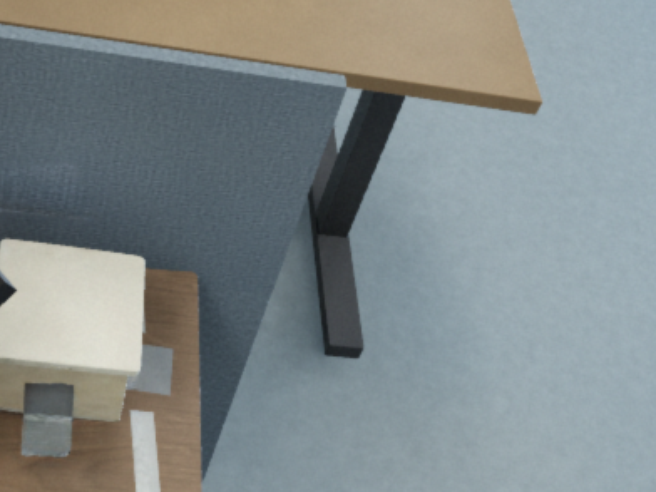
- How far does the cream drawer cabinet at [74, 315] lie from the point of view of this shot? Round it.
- 1.1 m
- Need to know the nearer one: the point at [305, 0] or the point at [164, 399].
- the point at [164, 399]
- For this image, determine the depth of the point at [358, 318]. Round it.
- 2.3 m
